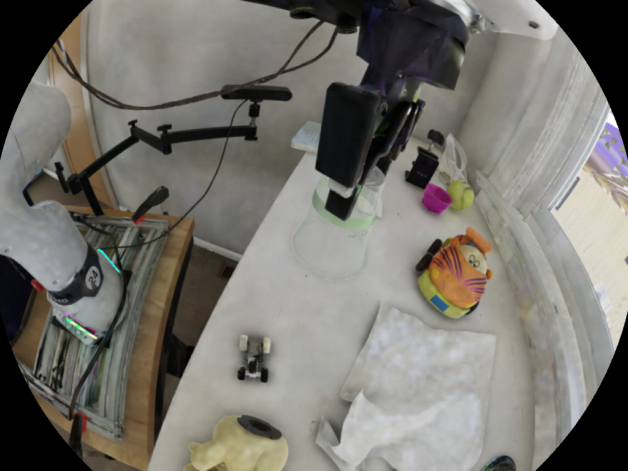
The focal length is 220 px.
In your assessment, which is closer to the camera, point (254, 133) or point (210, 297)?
point (254, 133)

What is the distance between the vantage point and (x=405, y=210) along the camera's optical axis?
35.4 centimetres

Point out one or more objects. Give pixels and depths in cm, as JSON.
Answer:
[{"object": "yellow-green tennis ball", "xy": [462, 189], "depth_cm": 36.1}, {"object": "tiny toy buggy", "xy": [252, 357], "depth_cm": 15.3}, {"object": "orange toy car", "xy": [455, 271], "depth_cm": 20.4}, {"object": "magenta cup", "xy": [439, 203], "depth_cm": 34.3}, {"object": "white crumpled sheet", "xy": [404, 413], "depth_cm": 12.4}, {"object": "black clamp", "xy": [419, 168], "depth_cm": 39.7}]

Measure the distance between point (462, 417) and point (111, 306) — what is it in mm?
512

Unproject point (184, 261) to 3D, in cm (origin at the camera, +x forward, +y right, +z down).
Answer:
(50.2, -33.2, 6.7)

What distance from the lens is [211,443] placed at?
79mm

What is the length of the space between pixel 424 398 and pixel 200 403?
186 mm

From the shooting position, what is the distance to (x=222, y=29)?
1.736ft

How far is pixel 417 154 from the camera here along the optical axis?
581 mm

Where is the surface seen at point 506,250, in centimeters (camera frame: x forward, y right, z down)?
(32.6, 38.5, 3.0)

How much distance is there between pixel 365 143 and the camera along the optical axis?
0.344 feet

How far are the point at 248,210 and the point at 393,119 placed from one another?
108.8cm

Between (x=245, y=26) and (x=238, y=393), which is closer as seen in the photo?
(x=238, y=393)

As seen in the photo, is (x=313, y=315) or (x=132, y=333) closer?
(x=313, y=315)

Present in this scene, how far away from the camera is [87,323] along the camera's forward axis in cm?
21.1

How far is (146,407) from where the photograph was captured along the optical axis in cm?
22.5

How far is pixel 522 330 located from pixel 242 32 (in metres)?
1.118

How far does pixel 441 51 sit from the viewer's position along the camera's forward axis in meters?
0.080
